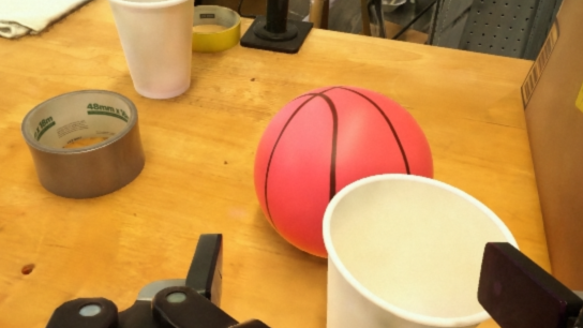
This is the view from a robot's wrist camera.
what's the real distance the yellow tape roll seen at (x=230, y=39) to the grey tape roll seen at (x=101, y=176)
They're about 27.2 cm apart.

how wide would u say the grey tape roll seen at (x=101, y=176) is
Close to 8.5 cm.

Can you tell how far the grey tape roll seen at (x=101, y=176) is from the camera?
Somewhere near 37.9 cm.

